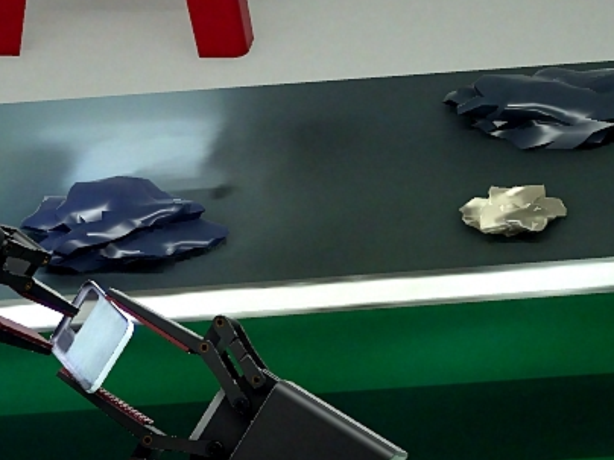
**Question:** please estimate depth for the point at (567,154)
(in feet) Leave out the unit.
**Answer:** 11.5

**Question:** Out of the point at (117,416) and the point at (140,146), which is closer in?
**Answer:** point at (117,416)

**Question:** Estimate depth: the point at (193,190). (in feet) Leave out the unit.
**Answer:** 11.4

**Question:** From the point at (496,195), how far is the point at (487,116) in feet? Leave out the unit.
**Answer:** 0.6

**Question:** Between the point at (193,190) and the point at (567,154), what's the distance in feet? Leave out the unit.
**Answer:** 1.1

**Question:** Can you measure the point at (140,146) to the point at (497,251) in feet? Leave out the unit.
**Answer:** 1.4

